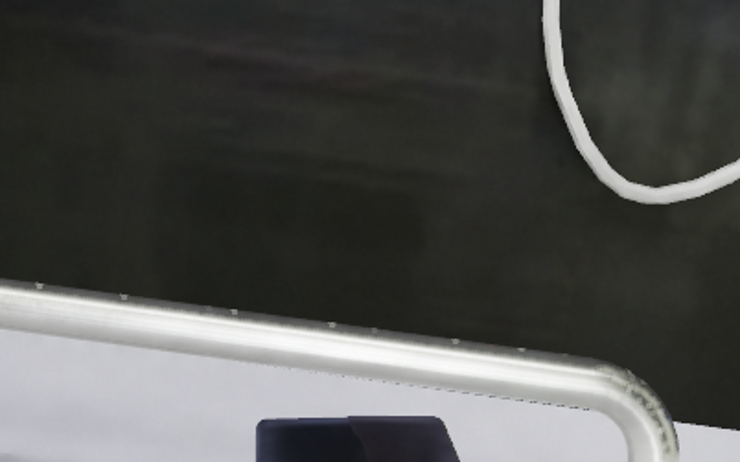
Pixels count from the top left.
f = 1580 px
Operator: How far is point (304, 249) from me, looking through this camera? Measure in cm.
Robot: Somewhere near 95.8 centimeters.
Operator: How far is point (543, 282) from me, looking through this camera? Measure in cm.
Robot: Somewhere near 97.2 centimeters.
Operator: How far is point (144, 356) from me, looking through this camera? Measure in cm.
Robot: Somewhere near 28.2 centimeters.
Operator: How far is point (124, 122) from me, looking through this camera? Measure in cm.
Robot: Somewhere near 93.4 centimeters.
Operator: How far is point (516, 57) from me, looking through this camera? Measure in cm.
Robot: Somewhere near 94.3 centimeters.
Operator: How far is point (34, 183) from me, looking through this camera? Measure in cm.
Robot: Somewhere near 93.8 centimeters.
